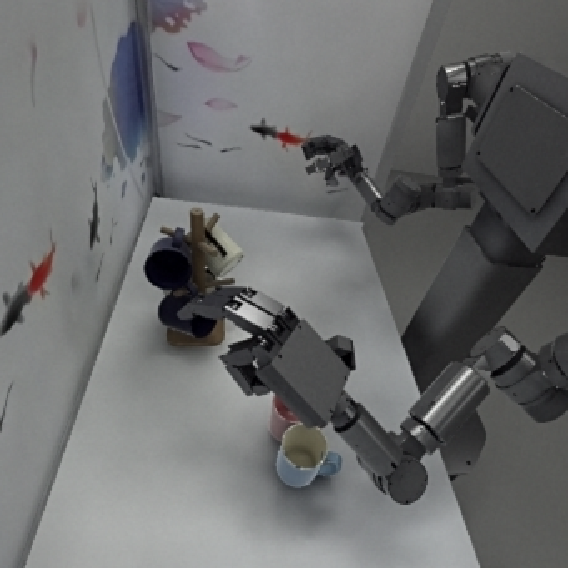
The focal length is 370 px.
Is the wooden mug rack @ (200, 249) more distant from the camera than 1 metre?
No.
How far back from the lens is the light blue mug @ (292, 467)?
0.595 metres.
Depth of the dark blue mug @ (169, 264) from the viewer?
0.786 metres.
Tell me the distance between the camera and pixel (563, 535).
1.307 metres.
